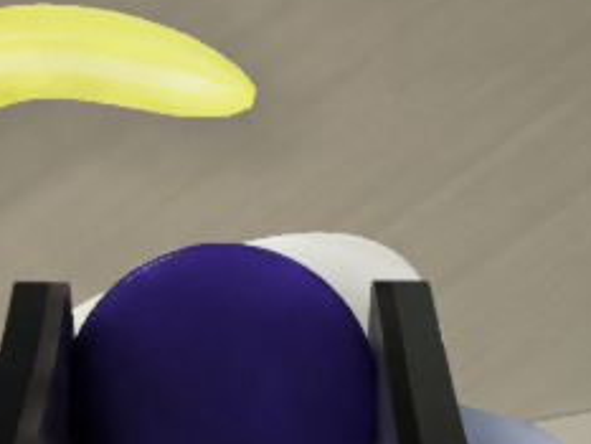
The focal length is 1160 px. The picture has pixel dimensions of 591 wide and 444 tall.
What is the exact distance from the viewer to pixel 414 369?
0.133 metres

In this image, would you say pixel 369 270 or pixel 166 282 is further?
pixel 369 270

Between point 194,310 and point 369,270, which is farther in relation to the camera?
point 369,270

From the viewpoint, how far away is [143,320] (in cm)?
14.5

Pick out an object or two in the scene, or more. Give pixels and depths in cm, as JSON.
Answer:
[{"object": "yellow banana", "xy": [13, 44], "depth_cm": 44.3}]

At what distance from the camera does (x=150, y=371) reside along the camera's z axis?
145 millimetres

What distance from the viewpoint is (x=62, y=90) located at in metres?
0.453

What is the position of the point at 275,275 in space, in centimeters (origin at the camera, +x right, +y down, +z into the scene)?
(-0.3, 0.7, 14.7)

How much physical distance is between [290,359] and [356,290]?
35 mm

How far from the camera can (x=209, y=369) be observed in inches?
5.71

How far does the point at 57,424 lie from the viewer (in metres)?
0.134

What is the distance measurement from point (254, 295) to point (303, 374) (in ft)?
0.038

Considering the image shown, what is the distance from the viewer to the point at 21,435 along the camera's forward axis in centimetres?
12.1

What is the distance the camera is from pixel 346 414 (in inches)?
5.72

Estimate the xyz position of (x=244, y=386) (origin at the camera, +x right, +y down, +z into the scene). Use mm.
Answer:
(-6, 21, 145)

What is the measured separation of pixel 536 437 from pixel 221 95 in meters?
0.340
